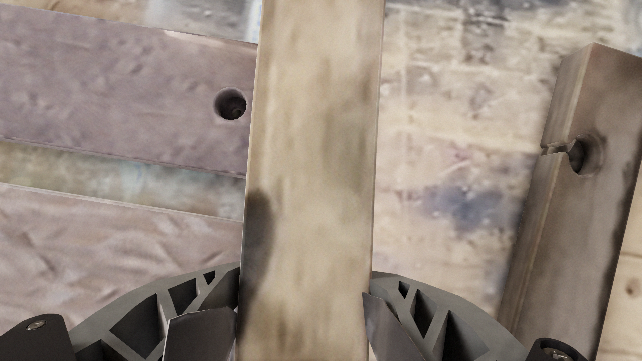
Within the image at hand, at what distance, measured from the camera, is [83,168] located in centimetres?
18.0

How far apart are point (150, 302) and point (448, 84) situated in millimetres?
182

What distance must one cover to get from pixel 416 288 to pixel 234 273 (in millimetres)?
58

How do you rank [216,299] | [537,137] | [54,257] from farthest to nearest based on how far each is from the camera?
[537,137] > [54,257] > [216,299]

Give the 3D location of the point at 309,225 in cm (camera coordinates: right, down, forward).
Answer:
(-0.4, 1.5, 10.7)

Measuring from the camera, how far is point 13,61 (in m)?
0.17

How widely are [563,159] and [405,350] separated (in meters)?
0.15

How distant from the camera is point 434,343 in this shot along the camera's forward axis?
0.224ft

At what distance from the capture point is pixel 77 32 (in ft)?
0.55

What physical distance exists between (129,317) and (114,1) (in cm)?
19.6

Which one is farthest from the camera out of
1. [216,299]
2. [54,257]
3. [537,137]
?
[537,137]

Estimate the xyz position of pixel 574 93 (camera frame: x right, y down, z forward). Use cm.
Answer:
(13.4, -4.6, 17.3)

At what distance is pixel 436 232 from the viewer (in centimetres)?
18.1

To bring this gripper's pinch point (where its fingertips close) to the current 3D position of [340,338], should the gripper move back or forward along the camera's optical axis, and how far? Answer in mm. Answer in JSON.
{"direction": "back", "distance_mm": 18}

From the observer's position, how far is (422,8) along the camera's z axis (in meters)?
0.20

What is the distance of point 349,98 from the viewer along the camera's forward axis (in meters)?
0.11

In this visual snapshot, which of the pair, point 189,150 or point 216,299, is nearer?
point 216,299

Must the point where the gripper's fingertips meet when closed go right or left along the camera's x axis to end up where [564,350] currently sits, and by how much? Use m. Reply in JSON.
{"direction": "right", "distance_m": 0.050}

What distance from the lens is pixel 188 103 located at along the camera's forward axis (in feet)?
0.54

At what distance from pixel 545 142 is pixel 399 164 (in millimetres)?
82

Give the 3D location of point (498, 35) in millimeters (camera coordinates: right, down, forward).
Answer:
(106, -87, 196)

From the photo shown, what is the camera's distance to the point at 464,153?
7.36 inches

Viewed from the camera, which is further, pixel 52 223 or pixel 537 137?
pixel 537 137

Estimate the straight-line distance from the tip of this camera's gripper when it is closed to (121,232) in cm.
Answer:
9.9

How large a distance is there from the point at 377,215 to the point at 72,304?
0.15 meters

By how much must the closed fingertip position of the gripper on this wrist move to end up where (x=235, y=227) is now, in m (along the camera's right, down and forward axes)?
(-0.036, -0.016, 0.040)

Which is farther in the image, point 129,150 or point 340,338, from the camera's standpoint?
point 129,150
